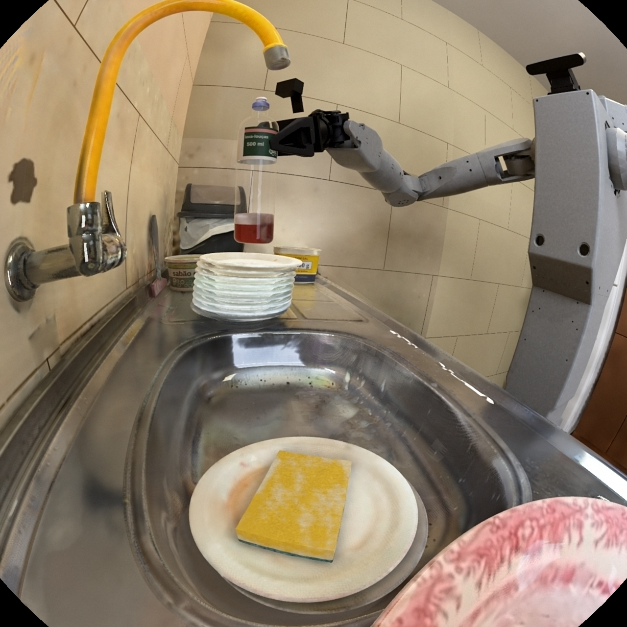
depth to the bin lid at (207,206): 73.8 cm
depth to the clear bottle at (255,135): 33.8 cm
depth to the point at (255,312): 47.1 cm
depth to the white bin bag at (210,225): 74.2 cm
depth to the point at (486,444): 24.4 cm
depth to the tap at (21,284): 14.4 cm
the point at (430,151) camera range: 110.6 cm
